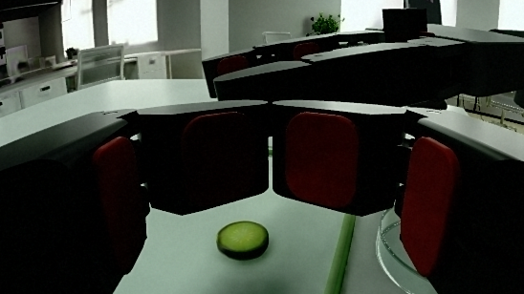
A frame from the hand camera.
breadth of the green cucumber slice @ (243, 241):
0.032 meters
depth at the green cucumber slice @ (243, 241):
0.182 meters
